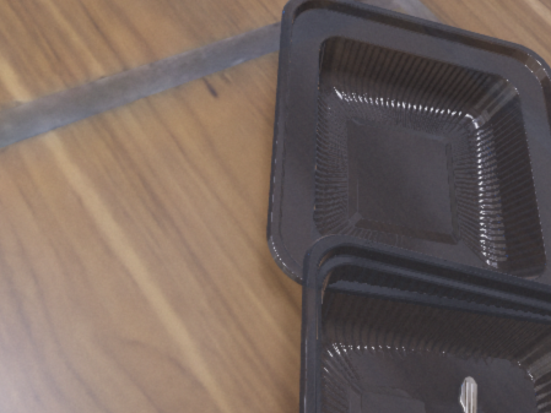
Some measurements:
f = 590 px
Which is nearer to the camera, would you say: the spot at pixel <140, 151> or the spot at pixel <14, 251>?
the spot at pixel <14, 251>
If I'm looking through this camera, how far away is the key seen at <471, 396>?
241 millimetres
In this picture, how far from the camera is the spot at pixel <184, 124>?
283 millimetres
Does the spot at pixel <265, 34> appear deeper in the image than the spot at pixel <39, 129>? (yes/no)
yes
depth from camera for the spot at pixel <144, 45>
302 millimetres
